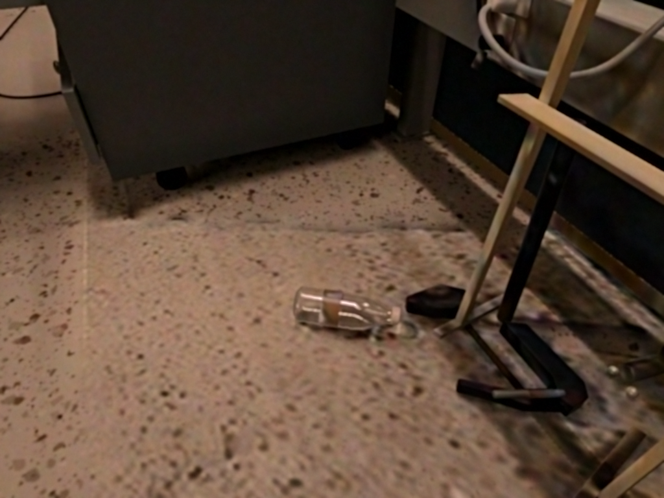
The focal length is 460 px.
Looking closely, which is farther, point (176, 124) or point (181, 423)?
point (176, 124)

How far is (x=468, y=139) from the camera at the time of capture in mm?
1057

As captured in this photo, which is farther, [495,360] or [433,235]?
[433,235]

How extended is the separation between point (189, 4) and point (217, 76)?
0.409 ft

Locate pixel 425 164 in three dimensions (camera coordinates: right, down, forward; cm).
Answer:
(22.4, -20.2, 109.1)

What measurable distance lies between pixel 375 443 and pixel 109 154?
672 millimetres

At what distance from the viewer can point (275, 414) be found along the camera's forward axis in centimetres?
63.2

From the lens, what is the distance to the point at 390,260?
2.800 ft

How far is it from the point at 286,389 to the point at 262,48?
59.4cm

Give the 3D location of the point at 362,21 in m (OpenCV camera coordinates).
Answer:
(0.059, -0.437, 0.876)

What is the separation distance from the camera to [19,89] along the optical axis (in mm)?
1328

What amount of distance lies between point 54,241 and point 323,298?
21.60 inches

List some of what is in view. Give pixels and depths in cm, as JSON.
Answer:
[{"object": "clear plastic bottle", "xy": [343, 314], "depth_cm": 70.4}]

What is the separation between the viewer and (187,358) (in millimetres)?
692

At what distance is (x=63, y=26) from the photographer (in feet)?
2.233

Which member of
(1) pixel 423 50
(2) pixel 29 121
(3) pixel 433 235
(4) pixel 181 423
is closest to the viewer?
(4) pixel 181 423

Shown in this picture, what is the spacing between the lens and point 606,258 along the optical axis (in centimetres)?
81.4

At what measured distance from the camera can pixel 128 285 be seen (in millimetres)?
795
